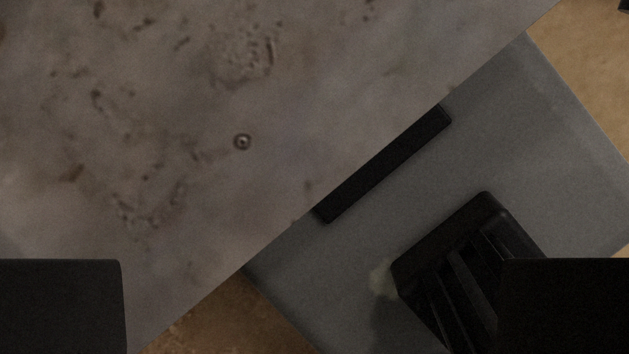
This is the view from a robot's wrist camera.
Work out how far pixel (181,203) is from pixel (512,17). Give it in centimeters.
19.2 cm

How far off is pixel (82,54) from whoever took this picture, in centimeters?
32.0 cm

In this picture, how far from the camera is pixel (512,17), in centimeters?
31.7 cm

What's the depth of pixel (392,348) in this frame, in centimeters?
85.8 cm

